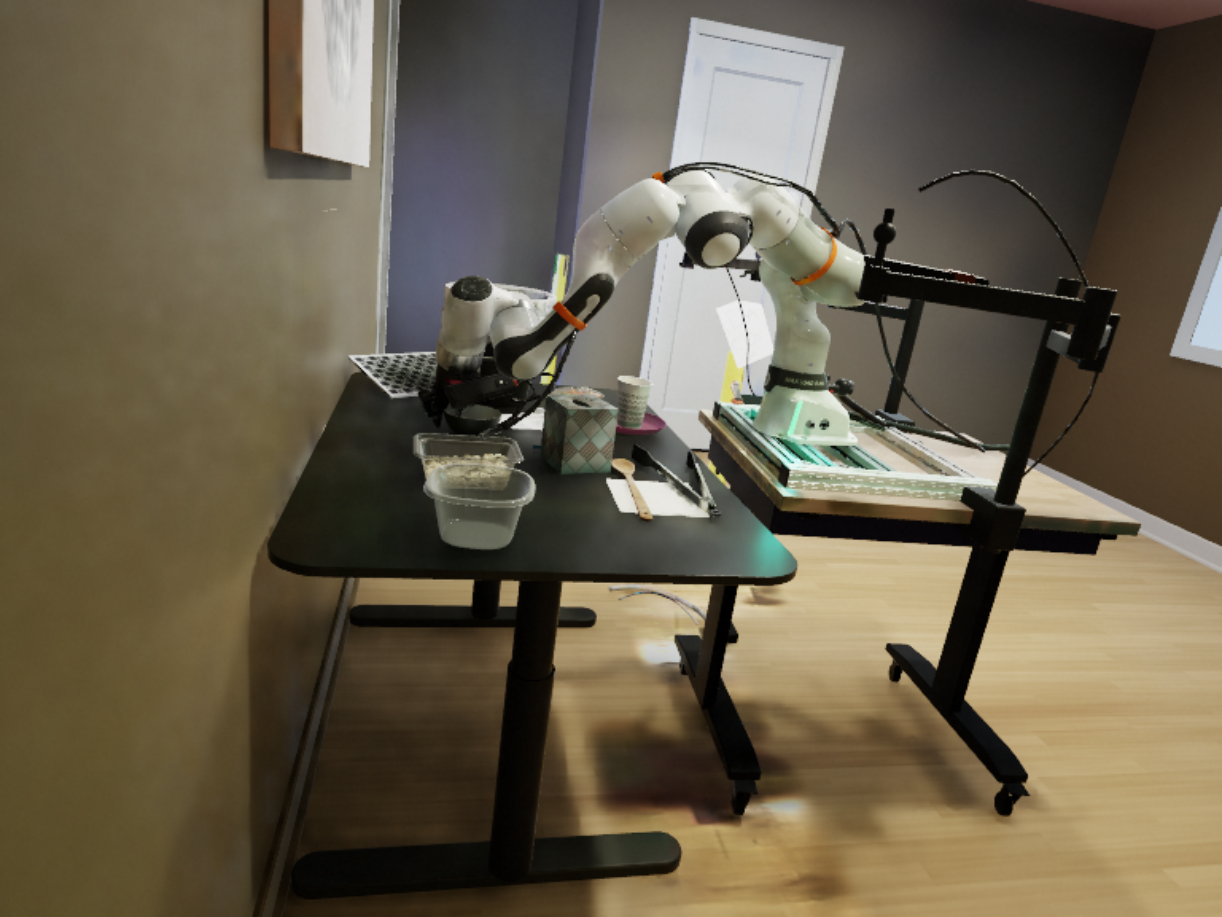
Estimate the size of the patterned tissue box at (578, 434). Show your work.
Actual size: about 14.7 cm
Edge pixels: (542, 431), (614, 438)
Size in the image = sqrt((614 - 542)^2 + (438 - 431)^2) = 72 px
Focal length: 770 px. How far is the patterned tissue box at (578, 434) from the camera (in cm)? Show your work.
Depth = focal length * actual size / size in the image = 770 * 14.7 / 72 = 157.2 cm
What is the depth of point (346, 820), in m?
1.512
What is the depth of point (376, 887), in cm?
135.4
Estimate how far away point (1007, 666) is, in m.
2.434
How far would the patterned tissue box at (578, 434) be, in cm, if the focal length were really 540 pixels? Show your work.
Depth = focal length * actual size / size in the image = 540 * 14.7 / 72 = 110.2 cm
